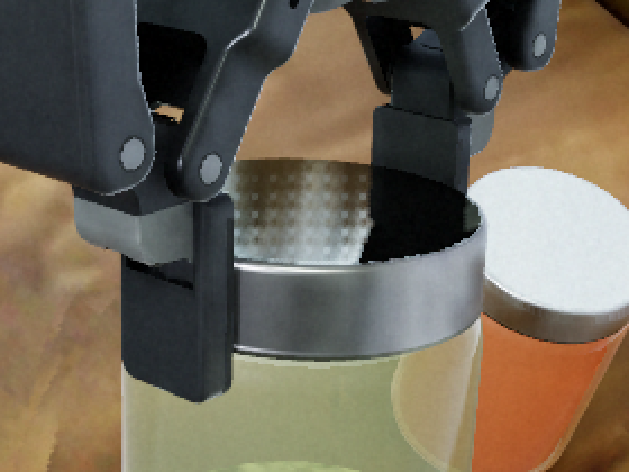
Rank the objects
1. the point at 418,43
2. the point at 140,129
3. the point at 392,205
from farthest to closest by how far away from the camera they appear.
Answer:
the point at 418,43
the point at 392,205
the point at 140,129

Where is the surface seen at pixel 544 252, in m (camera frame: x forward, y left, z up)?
(0.482, -0.080, -0.006)

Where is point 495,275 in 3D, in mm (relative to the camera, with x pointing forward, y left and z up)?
(469, -61, -13)

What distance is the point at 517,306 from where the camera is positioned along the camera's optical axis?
0.467 m

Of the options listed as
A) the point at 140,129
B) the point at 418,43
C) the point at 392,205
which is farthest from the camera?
the point at 418,43

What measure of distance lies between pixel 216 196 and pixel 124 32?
0.130ft

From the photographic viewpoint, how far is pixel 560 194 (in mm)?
505

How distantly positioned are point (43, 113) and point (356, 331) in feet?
0.225

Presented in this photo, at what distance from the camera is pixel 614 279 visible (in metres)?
0.479

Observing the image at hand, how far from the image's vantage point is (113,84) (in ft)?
0.675

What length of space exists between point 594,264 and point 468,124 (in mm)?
206

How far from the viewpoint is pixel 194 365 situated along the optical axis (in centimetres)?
24.2

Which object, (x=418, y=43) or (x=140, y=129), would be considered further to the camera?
(x=418, y=43)

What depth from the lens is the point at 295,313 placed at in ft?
0.795

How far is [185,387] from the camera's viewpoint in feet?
0.805

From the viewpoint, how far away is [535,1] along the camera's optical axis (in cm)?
29.4

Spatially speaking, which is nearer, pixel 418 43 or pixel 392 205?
pixel 392 205

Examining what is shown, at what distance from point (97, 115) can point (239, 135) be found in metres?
0.033

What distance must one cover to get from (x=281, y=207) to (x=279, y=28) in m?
0.053

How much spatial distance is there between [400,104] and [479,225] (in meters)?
0.043

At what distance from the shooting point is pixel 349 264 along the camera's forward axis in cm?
24.2

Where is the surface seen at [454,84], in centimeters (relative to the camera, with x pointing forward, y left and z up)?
(28.4, -2.9, 3.1)
